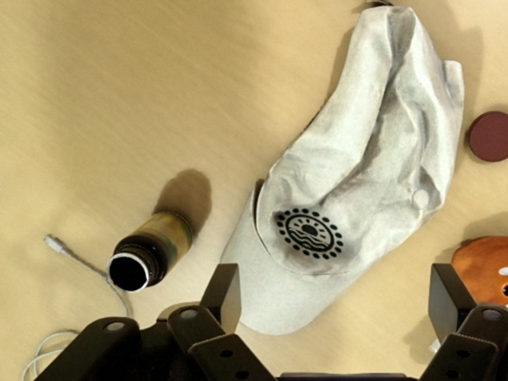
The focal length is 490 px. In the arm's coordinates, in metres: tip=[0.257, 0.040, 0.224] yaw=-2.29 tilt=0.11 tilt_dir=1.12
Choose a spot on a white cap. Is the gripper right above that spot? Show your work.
White cap: at (380, 162)
Spot straight below the gripper: (353, 158)
Offset right in the picture ≈ 0.022 m
Offset up in the picture ≈ -0.002 m
Picture right, in the arm's axes = (cos(yaw), sin(yaw)) = (cos(-2.29), sin(-2.29)) = (-0.659, -0.752)
Picture up, in the arm's axes = (-sin(yaw), cos(yaw)) = (0.752, -0.659)
Move = offset right * picture right + offset up * picture up = 0.022 * (-0.659, -0.752) + (-0.002) * (0.752, -0.659) = (-0.016, -0.015) m
Goal = tip + move = (0.257, 0.040) + (-0.016, -0.015) = (0.241, 0.025) m
Length of the move = sqrt((-0.016)^2 + (-0.015)^2) = 0.022 m
Lined up (within 0.02 m)? 0.022 >= 0.02, so no
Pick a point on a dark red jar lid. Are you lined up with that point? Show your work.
Dark red jar lid: at (503, 130)
Spot straight below the gripper: (353, 158)
Offset right in the picture ≈ 0.118 m
Offset up in the picture ≈ 0.021 m
Picture right, in the arm's axes = (cos(yaw), sin(yaw)) = (cos(-2.29), sin(-2.29)) = (-0.659, -0.752)
Picture up, in the arm's axes = (-sin(yaw), cos(yaw)) = (0.752, -0.659)
Move = offset right * picture right + offset up * picture up = 0.118 * (-0.659, -0.752) + 0.021 * (0.752, -0.659) = (-0.062, -0.103) m
Goal = tip + move = (0.257, 0.040) + (-0.062, -0.103) = (0.195, -0.063) m
Length of the move = sqrt((-0.062)^2 + (-0.103)^2) = 0.120 m
Lined up (within 0.02 m)? 0.120 >= 0.02, so no
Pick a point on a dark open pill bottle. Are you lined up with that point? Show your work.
Dark open pill bottle: at (150, 255)
Spot straight below the gripper: (353, 158)
Offset right in the picture ≈ -0.159 m
Offset up in the picture ≈ -0.074 m
Picture right, in the arm's axes = (cos(yaw), sin(yaw)) = (cos(-2.29), sin(-2.29)) = (-0.659, -0.752)
Picture up, in the arm's axes = (-sin(yaw), cos(yaw)) = (0.752, -0.659)
Move = offset right * picture right + offset up * picture up = -0.159 * (-0.659, -0.752) + (-0.074) * (0.752, -0.659) = (0.049, 0.168) m
Goal = tip + move = (0.257, 0.040) + (0.049, 0.168) = (0.306, 0.208) m
Length of the move = sqrt(0.049^2 + 0.168^2) = 0.175 m
Lined up (within 0.02 m)? 0.175 >= 0.02, so no
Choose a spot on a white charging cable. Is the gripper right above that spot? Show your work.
White charging cable: at (61, 249)
Spot straight below the gripper: (353, 158)
Offset right in the picture ≈ -0.284 m
Offset up in the picture ≈ -0.104 m
Picture right, in the arm's axes = (cos(yaw), sin(yaw)) = (cos(-2.29), sin(-2.29)) = (-0.659, -0.752)
Picture up, in the arm's axes = (-sin(yaw), cos(yaw)) = (0.752, -0.659)
Move = offset right * picture right + offset up * picture up = -0.284 * (-0.659, -0.752) + (-0.104) * (0.752, -0.659) = (0.109, 0.282) m
Goal = tip + move = (0.257, 0.040) + (0.109, 0.282) = (0.366, 0.322) m
Length of the move = sqrt(0.109^2 + 0.282^2) = 0.302 m
Lined up (within 0.02 m)? 0.302 >= 0.02, so no
